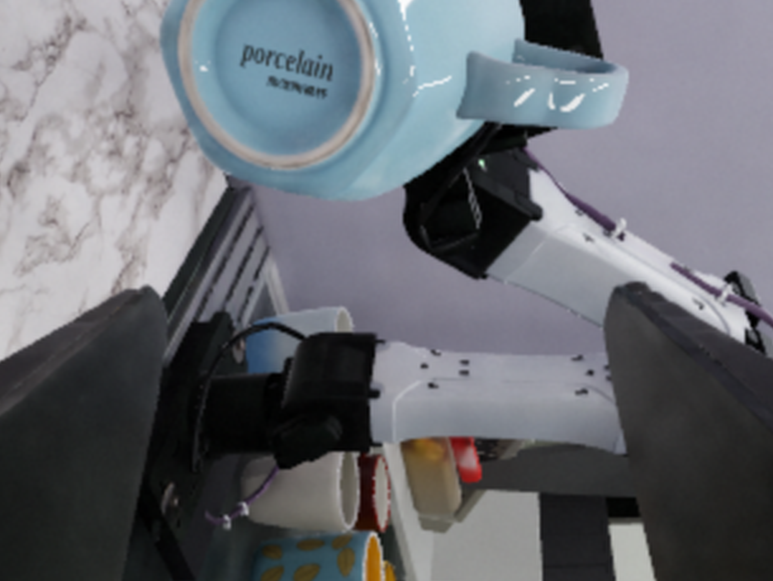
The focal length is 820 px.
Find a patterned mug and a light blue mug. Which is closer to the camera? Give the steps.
Patterned mug: at (292, 567), depth ≈ 77.5 cm
Light blue mug: at (287, 21), depth ≈ 18.0 cm
Depths: 18.0 < 77.5
Answer: light blue mug
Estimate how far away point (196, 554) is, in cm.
63.6
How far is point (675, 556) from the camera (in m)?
0.116
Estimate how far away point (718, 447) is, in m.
0.099
